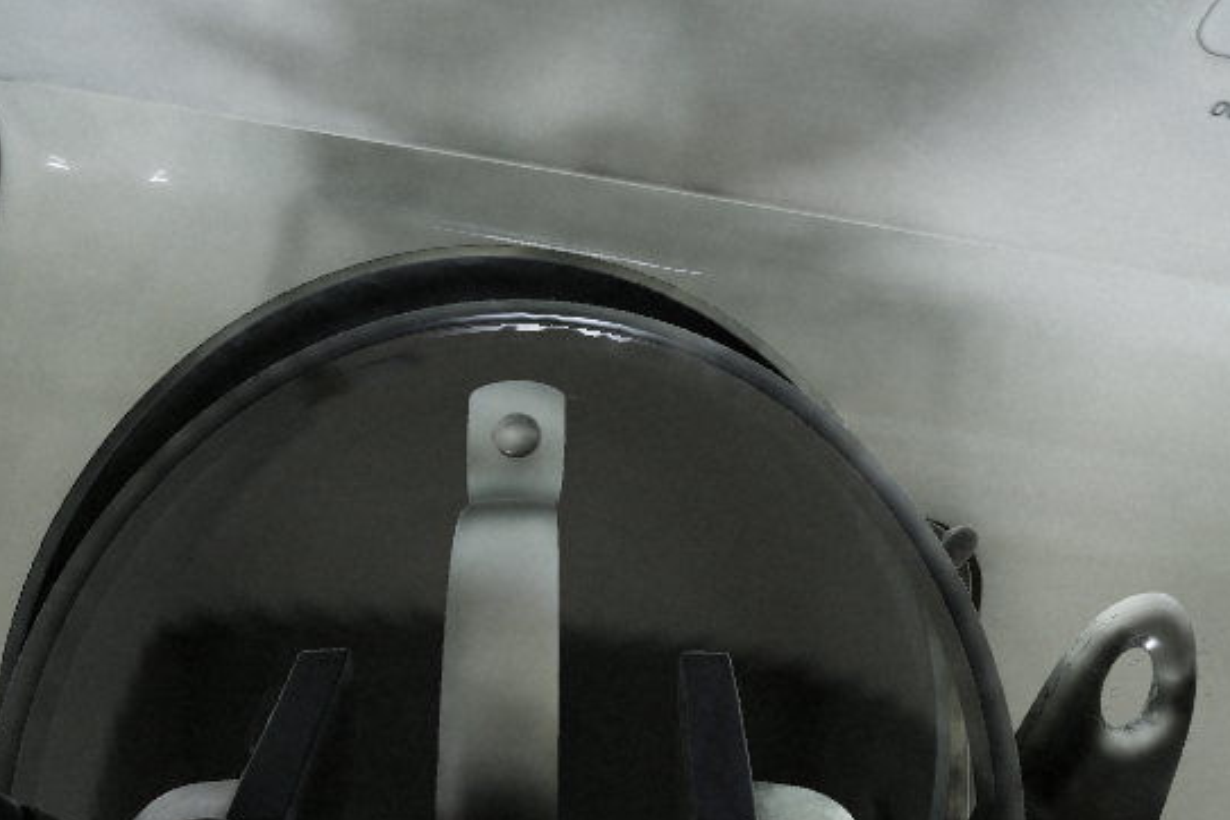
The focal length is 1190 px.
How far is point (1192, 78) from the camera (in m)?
0.19
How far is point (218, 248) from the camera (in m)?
0.35
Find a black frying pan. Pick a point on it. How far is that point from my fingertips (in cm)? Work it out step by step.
Where the fingertips would meet: pixel (517, 694), depth ≈ 17.6 cm
Black frying pan: pixel (1074, 775), depth ≈ 21.9 cm
Ahead = object depth − fingertip depth = 21.9 − 17.6 = 4.3 cm
Right of the fingertips ≈ 10.0 cm
Down from the fingertips ≈ 3.0 cm
Straight-line distance = √(ahead² + right² + down²) = √(4.3² + 10.0² + 3.0²) = 11.3 cm
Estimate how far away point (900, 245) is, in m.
0.33
